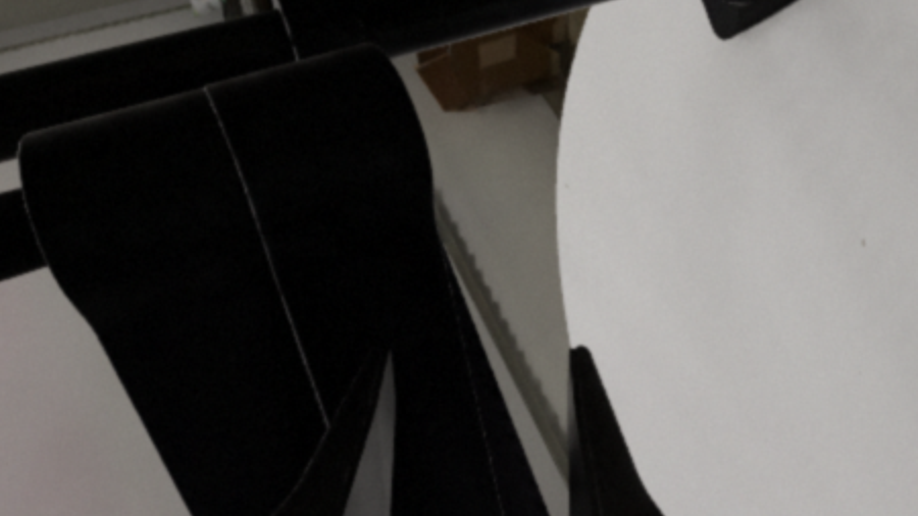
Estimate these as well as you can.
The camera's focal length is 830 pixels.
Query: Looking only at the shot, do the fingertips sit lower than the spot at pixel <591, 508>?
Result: no
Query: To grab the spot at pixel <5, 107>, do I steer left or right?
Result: left
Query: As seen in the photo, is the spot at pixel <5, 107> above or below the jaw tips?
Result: above
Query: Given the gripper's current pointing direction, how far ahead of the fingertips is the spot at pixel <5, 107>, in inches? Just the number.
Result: 5.4
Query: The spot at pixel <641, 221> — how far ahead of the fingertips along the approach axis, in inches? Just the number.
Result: 14.3
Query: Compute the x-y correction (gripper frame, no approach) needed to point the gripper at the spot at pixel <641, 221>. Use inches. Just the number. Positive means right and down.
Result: (3.3, 7.1)
